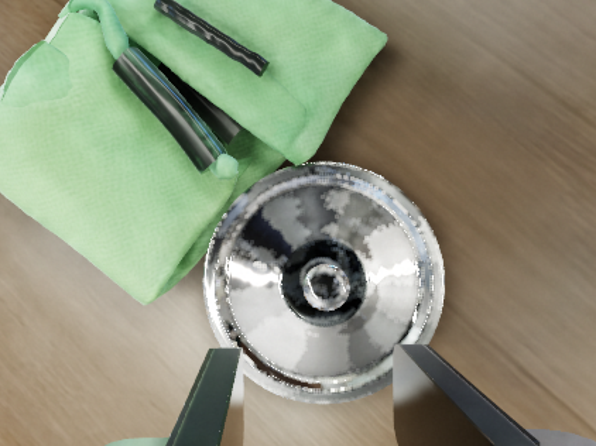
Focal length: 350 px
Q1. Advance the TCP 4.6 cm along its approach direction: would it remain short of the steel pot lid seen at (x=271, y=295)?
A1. Yep

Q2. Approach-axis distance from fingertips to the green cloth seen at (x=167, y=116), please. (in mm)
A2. About 46 mm

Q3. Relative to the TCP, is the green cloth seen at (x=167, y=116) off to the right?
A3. Nope

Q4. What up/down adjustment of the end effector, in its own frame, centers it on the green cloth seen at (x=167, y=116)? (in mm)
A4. Up by 75 mm

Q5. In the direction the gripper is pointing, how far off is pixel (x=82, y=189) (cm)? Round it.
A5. About 5 cm

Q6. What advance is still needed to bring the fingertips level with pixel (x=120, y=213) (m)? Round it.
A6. About 0.05 m

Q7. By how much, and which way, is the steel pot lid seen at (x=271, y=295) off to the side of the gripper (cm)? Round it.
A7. Left by 1 cm

